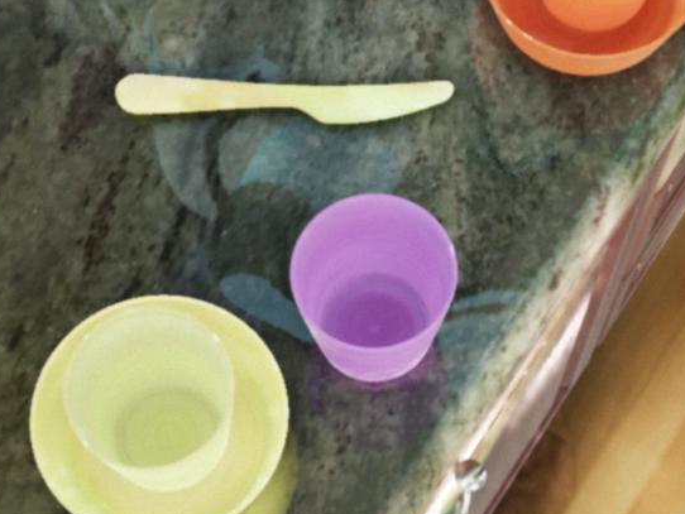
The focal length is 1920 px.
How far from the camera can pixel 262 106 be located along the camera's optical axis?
0.993 metres

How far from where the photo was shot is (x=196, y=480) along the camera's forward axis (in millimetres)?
908

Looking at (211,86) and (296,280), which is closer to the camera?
(296,280)

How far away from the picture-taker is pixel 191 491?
0.923 metres

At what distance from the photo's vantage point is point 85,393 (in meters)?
0.884

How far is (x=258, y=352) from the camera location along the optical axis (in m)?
0.911

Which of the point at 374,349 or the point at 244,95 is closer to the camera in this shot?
the point at 374,349

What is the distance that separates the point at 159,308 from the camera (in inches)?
34.15

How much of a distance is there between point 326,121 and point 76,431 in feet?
0.755

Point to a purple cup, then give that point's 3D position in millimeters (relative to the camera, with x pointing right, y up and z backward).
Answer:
(364,260), at (11, -2, -942)

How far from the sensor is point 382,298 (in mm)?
956

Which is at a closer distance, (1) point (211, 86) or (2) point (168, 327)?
(2) point (168, 327)

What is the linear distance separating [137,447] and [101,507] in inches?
1.32

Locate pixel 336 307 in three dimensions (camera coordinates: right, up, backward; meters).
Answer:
(-0.003, -0.025, -0.955)

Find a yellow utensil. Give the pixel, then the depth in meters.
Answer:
(322, 104), 0.991 meters

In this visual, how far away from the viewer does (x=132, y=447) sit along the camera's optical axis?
0.930m

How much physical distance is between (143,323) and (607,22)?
0.293m

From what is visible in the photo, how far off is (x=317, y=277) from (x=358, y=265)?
2.9cm

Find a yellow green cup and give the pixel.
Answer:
[138,360]

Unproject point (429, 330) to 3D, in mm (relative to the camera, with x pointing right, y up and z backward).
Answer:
(39, -33, -862)
